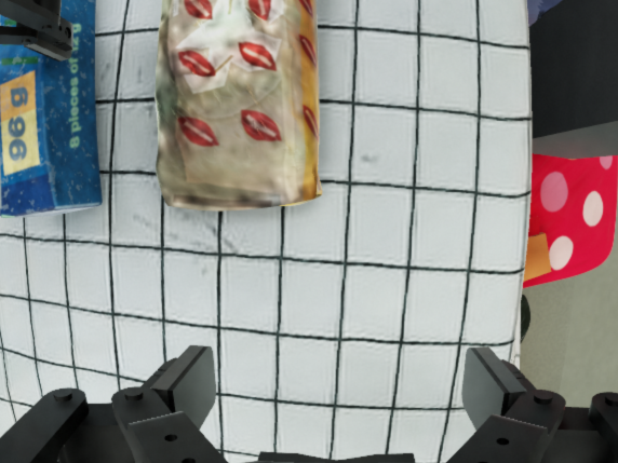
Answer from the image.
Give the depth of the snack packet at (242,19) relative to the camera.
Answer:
20.2 cm or so.
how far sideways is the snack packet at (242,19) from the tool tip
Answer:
Best guess: 5.0 cm to the left.
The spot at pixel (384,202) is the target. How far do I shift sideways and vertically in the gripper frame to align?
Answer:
Go 2.5 cm to the right and 5.3 cm up.
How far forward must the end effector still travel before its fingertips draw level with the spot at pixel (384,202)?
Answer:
11.5 cm more.
